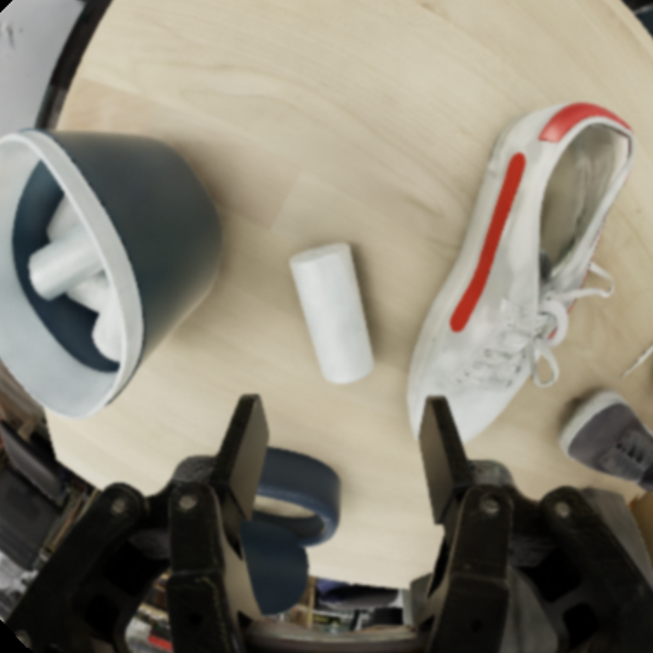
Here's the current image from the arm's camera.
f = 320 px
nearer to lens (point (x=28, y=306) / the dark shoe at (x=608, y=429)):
Point (x=28, y=306)
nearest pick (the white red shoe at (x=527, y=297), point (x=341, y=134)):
The white red shoe at (x=527, y=297)
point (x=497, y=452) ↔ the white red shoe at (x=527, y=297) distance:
215 millimeters
